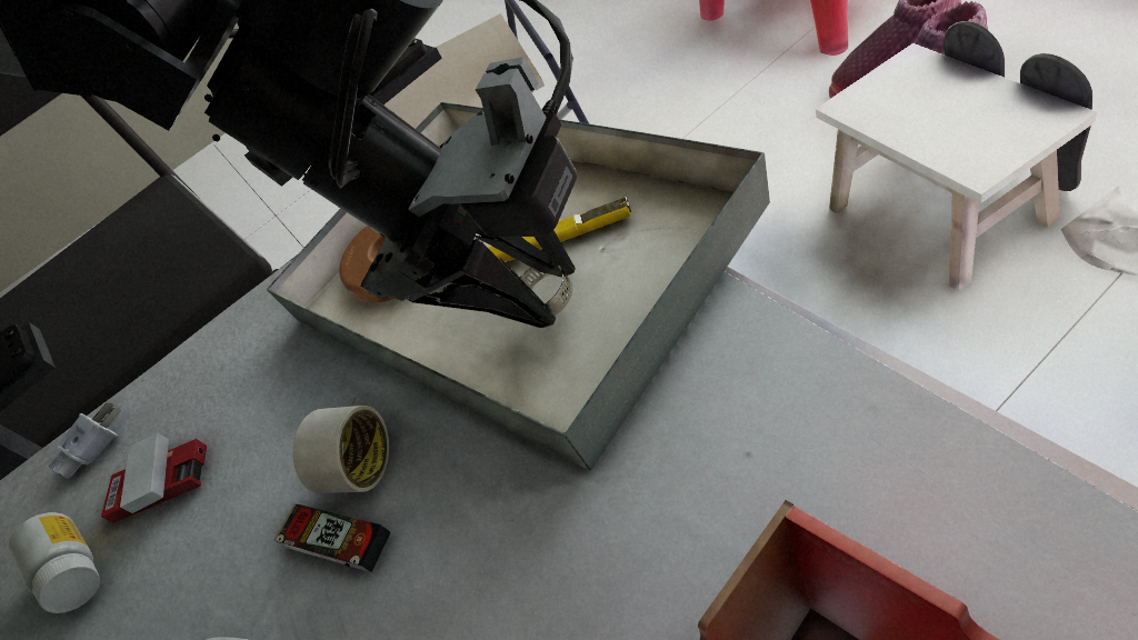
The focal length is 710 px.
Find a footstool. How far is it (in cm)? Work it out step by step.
Pixel: (909, 100)
Edge pixels: (837, 130), (1059, 213)
Apparent size = √((1059 − 837)² + (213 − 130)²) = 237 px
Actual size ≈ 32.7 cm
Depth = focal length × actual size ÷ apparent size = 710 × 32.7 ÷ 237 = 98.0 cm
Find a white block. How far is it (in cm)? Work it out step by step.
Pixel: (150, 490)
Edge pixels: (140, 508), (150, 436)
Apparent size = √((150 − 140)² + (508 − 436)²) = 73 px
Actual size ≈ 5.1 cm
Depth = focal length × actual size ÷ apparent size = 710 × 5.1 ÷ 73 = 49.6 cm
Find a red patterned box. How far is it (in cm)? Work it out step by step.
Pixel: (333, 546)
Edge pixels: (326, 558), (337, 514)
Apparent size = √((337 − 326)² + (558 − 514)²) = 45 px
Actual size ≈ 2.5 cm
Depth = focal length × actual size ÷ apparent size = 710 × 2.5 ÷ 45 = 39.4 cm
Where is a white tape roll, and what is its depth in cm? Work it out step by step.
Pixel: (328, 427)
Edge pixels: (292, 451), (388, 447)
Apparent size = √((388 − 292)² + (451 − 447)²) = 96 px
Actual size ≈ 5.7 cm
Depth = focal length × actual size ÷ apparent size = 710 × 5.7 ÷ 96 = 42.2 cm
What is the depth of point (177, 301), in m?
0.858
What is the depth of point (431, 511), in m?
0.402
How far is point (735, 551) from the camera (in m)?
0.331
